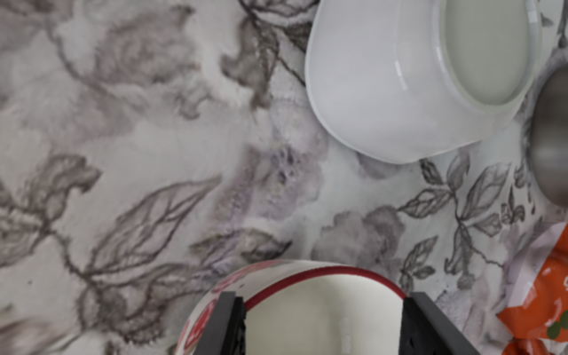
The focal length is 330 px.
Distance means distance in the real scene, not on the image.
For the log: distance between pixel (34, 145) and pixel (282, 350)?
14.7 cm

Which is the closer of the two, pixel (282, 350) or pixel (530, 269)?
Pixel (282, 350)

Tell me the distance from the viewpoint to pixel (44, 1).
12.6 cm

